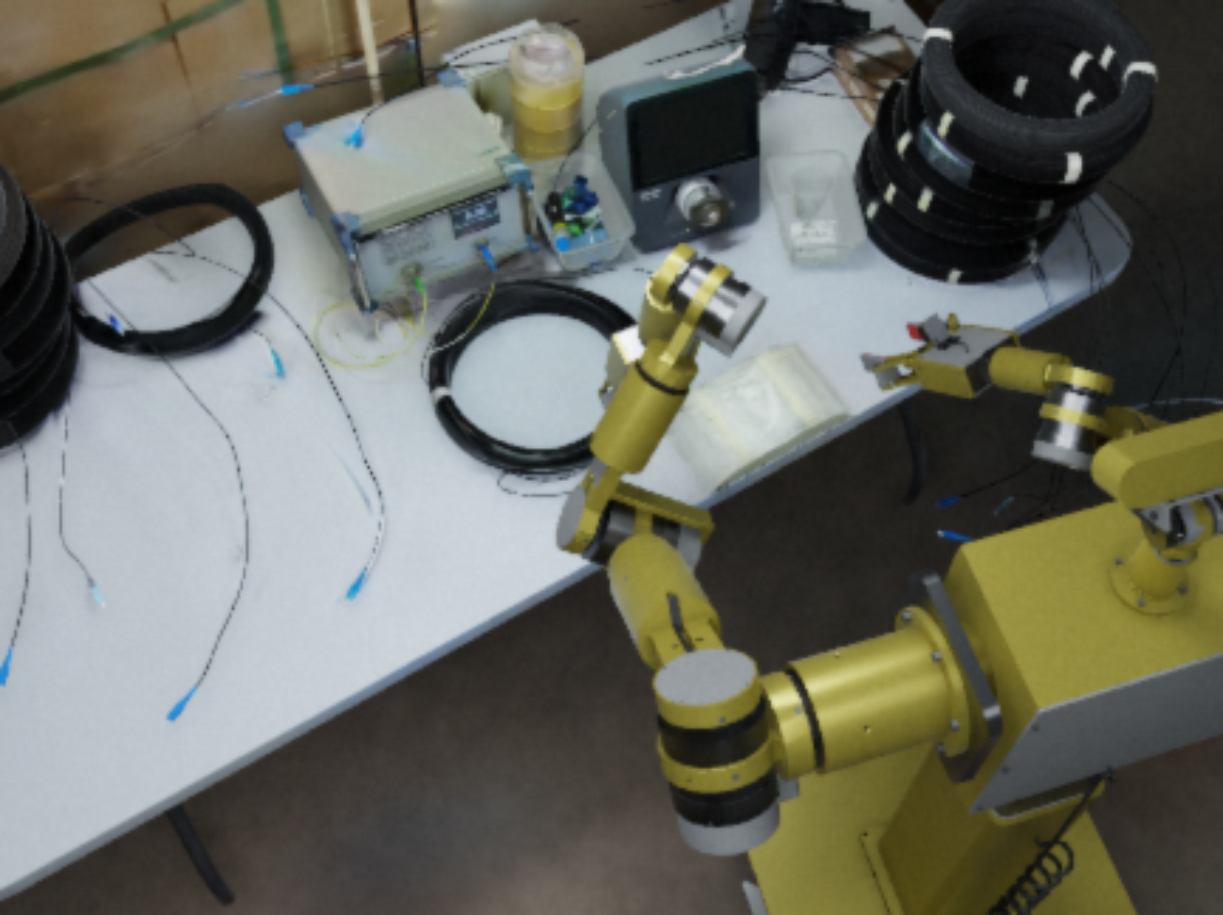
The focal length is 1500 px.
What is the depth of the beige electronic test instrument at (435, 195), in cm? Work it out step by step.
Actual span ≈ 28.7 cm
Edges: (333, 251), (516, 152)
Span in the image = √((516 − 333)² + (251 − 152)²) = 208 px
Depth = focal length × actual span ÷ span in the image = 1500 × 28.7 ÷ 208 = 207.0 cm
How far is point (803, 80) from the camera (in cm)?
239.6
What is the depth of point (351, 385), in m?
2.07
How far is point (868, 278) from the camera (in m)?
2.20
